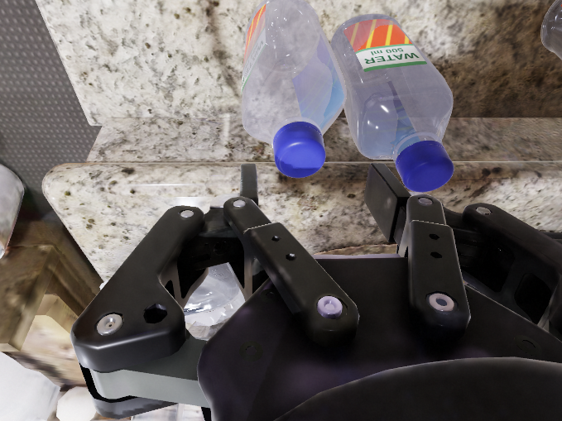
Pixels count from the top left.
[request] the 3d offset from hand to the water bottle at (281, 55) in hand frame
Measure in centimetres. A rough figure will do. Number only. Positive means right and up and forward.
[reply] [-1, 5, 7]
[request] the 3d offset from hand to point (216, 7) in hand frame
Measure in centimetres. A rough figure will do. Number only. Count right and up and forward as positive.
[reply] [-6, 8, 19]
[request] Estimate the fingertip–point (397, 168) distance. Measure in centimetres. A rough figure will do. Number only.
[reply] 8
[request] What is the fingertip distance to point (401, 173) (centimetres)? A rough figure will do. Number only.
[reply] 8
